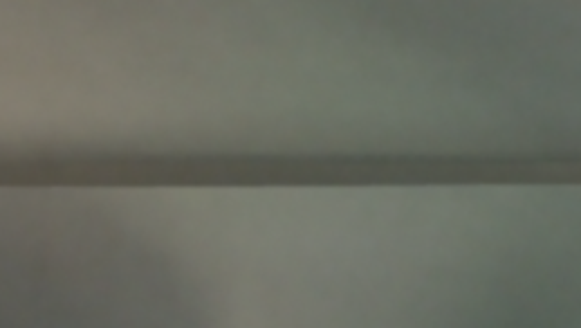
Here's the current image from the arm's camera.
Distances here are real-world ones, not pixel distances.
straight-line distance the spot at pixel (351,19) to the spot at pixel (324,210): 6.6 cm
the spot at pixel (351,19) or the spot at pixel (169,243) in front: The spot at pixel (351,19)
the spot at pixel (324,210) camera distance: 18.6 cm
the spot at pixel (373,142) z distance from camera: 18.9 cm
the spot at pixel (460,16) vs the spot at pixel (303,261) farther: The spot at pixel (303,261)
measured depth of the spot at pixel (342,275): 18.4 cm
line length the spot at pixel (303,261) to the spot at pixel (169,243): 2.3 cm
